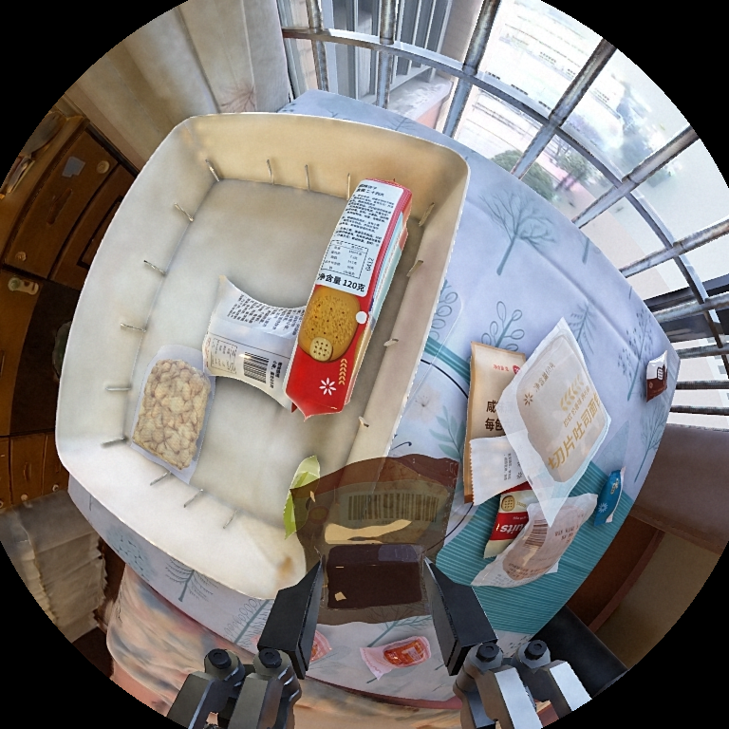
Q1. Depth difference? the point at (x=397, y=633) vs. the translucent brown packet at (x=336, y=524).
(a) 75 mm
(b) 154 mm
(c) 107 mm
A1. (c)

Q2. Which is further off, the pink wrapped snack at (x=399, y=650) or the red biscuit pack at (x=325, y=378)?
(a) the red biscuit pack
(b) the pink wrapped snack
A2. (b)

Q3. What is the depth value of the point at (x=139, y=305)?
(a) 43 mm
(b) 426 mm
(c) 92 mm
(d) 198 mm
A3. (d)

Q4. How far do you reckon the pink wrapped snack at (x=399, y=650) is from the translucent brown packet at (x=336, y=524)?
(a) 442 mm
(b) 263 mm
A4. (b)

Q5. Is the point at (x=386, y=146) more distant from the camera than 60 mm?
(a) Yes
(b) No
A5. (a)

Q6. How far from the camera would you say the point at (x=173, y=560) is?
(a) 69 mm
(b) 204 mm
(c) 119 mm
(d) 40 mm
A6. (b)

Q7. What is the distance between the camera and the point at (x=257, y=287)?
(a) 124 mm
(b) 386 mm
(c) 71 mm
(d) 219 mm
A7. (d)

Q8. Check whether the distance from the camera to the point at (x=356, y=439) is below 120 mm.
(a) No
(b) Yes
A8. (a)

